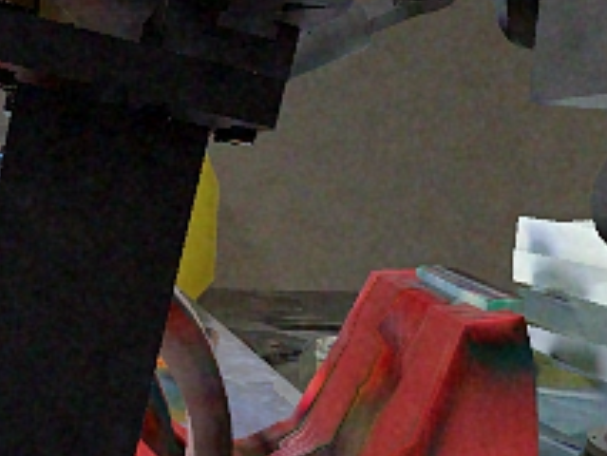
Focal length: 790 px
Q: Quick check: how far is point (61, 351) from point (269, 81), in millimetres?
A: 50
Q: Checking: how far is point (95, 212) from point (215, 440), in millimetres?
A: 63
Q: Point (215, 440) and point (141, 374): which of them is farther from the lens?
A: point (215, 440)
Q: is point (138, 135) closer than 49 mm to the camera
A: No
